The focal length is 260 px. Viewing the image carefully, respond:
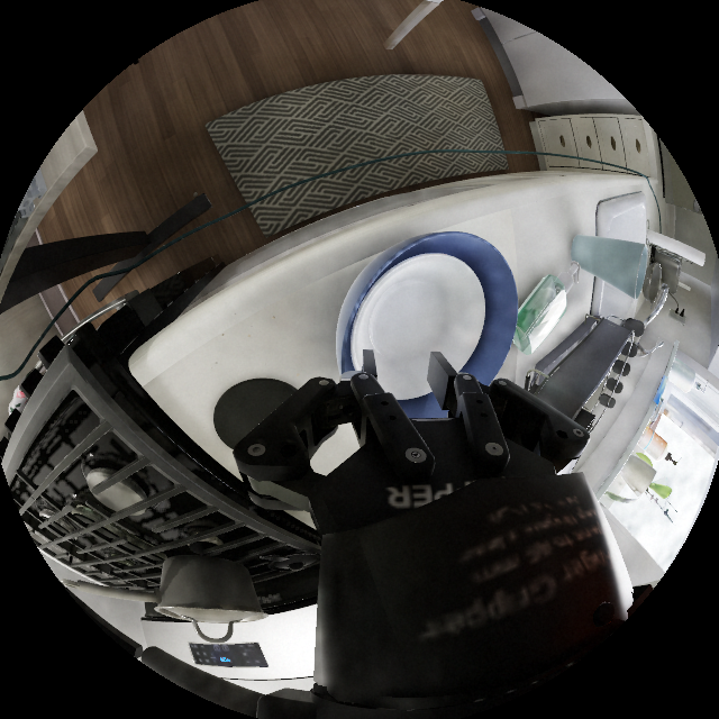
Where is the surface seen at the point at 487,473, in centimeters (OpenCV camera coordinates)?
(3.8, 3.4, 6.5)

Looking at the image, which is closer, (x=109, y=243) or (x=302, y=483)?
(x=302, y=483)

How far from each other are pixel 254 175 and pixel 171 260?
47.5cm

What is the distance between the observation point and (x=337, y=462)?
1.005ft

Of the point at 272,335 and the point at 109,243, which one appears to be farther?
the point at 109,243

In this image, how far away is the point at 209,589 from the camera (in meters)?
0.216

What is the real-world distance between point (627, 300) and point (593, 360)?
71.9 centimetres

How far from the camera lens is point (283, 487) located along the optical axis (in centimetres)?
6.9

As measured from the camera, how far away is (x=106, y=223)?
22.90 inches

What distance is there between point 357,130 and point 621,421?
1.453m

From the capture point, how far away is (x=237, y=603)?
0.723 ft

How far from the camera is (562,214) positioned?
25.5cm

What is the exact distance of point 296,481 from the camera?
0.071 m

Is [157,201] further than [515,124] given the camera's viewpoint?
No

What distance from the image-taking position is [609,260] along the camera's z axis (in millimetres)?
227

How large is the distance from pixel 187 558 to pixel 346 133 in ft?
4.562

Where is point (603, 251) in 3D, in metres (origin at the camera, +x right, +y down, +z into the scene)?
(0.362, -0.161, 0.233)
